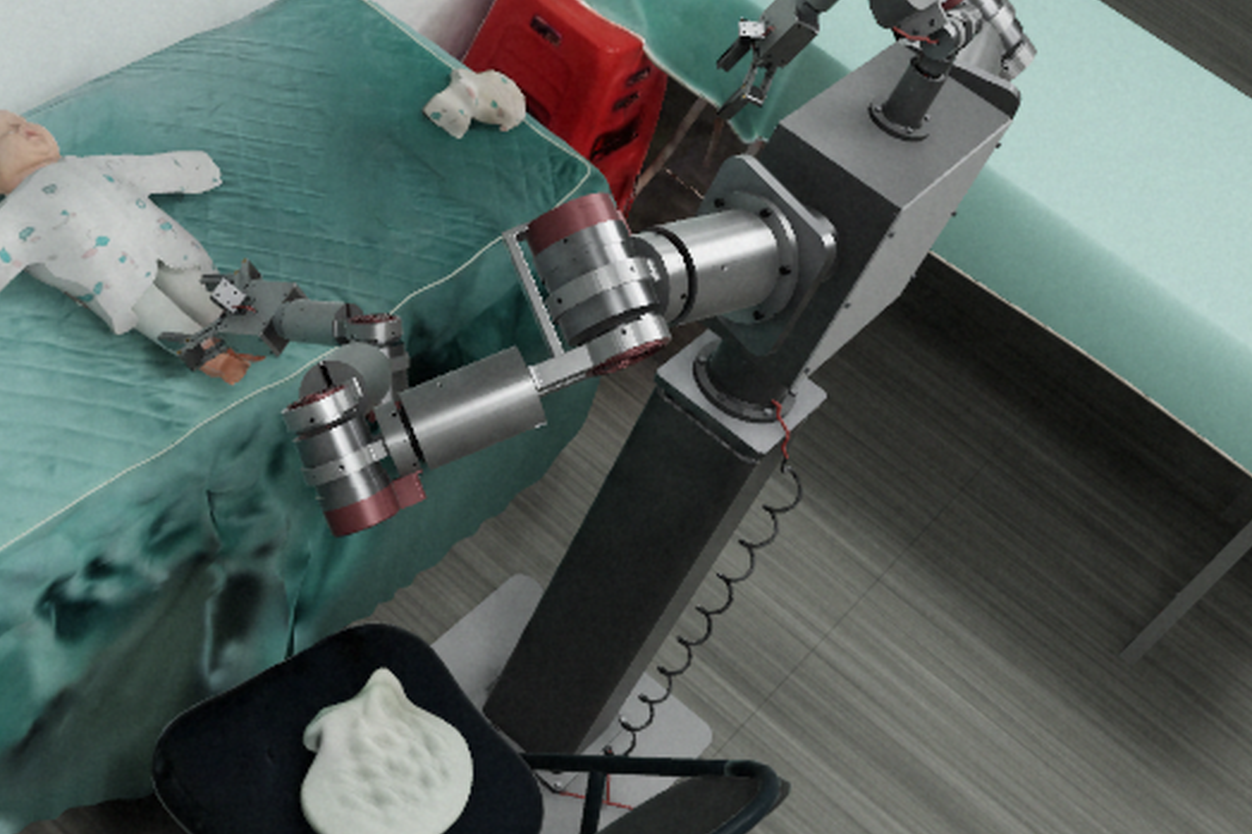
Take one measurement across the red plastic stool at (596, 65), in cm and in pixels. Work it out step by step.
True size ~ 19.8 cm
Endpoints: (552, 114), (629, 31)
Apparent size = sqrt((629 - 552)**2 + (114 - 31)**2) = 113 px
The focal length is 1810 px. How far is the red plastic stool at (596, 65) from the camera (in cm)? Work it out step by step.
Depth = focal length * true size / apparent size = 1810 * 19.8 / 113 = 317.2 cm
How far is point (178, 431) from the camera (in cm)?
224.7
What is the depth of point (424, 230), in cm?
258.9
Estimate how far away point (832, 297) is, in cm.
195.2
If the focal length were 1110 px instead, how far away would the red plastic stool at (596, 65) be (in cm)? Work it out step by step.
Depth = focal length * true size / apparent size = 1110 * 19.8 / 113 = 194.5 cm
